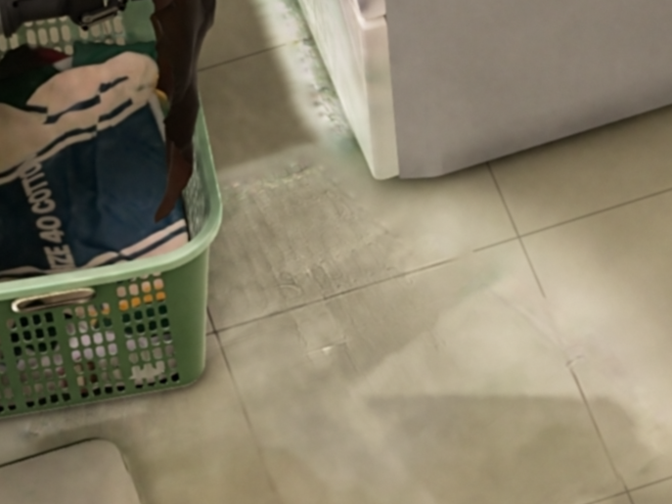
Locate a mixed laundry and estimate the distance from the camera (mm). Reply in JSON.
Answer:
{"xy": [11, 60], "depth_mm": 5158}

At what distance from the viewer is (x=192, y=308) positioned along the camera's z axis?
4.841 meters

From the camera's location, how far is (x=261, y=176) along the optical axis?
16.946ft

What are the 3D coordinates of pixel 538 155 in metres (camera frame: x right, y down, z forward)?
(0.249, -0.119, 5.158)

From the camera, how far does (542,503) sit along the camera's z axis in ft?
15.976

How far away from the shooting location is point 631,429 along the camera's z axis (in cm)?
492.0

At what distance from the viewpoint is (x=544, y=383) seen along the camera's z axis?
4965mm

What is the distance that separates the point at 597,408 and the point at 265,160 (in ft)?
1.801

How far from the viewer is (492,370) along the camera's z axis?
4.980 metres

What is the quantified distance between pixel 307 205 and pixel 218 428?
336mm

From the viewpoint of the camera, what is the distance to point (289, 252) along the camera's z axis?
5.096m

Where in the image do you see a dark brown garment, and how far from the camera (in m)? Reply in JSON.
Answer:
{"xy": [186, 9], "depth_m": 4.482}

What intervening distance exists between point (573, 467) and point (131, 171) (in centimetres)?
65.2

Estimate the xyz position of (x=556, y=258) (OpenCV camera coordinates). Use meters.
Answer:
(0.266, 0.008, 5.067)

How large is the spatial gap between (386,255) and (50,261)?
40.9 centimetres

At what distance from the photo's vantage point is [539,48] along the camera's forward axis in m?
4.990
